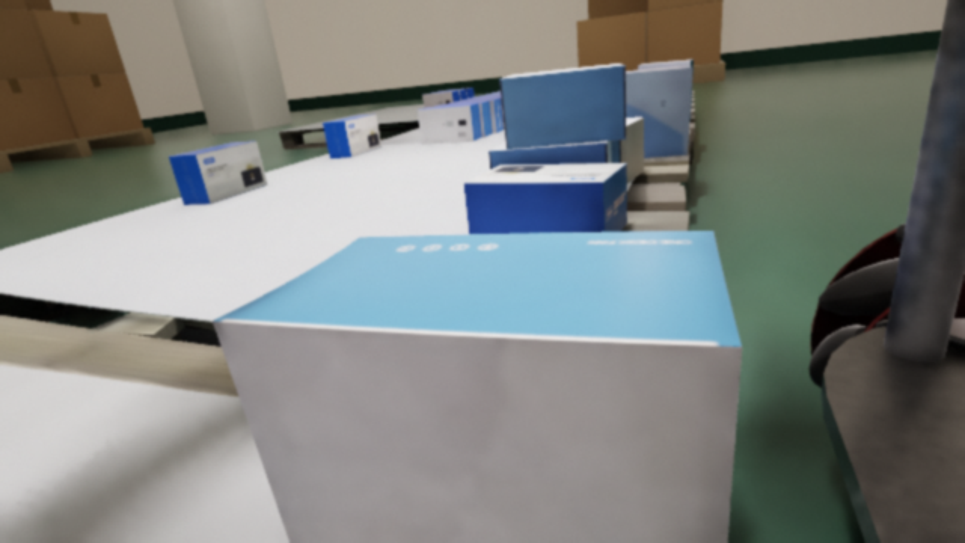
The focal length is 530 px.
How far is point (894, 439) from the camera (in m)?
0.174
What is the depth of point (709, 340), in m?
0.128
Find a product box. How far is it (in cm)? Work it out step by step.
Pixel: (211, 172)
Edge pixels: (176, 183), (262, 162)
Apparent size = sqrt((262 - 176)**2 + (183 - 162)**2) = 89 px
Real size ~ 17.4 cm
Distance = focal length * real size / apparent size = 530 * 17.4 / 89 = 103.6 cm
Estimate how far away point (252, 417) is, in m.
0.182
